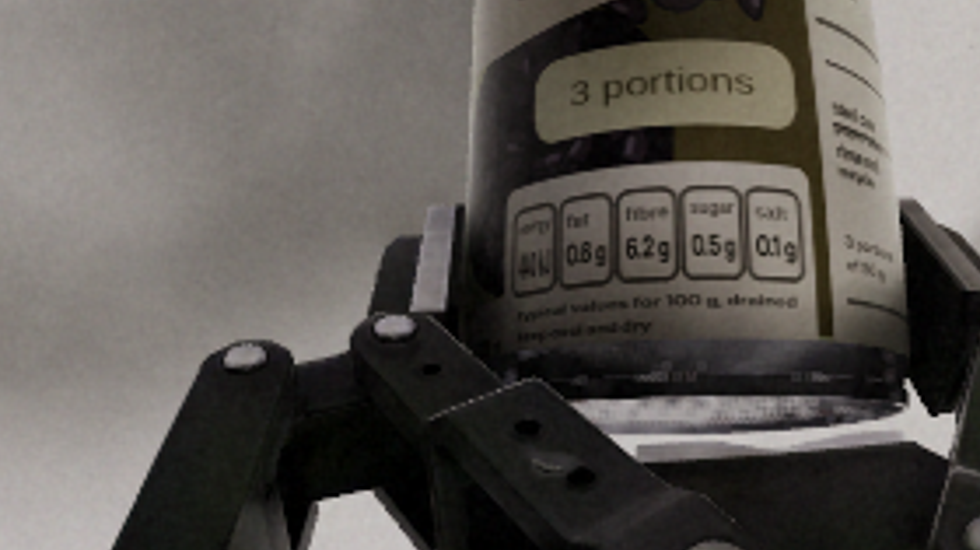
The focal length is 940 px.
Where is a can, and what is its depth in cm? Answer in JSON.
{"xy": [712, 218], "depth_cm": 11.8}
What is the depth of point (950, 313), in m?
0.127
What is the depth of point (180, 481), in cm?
9.1
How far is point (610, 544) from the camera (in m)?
0.073
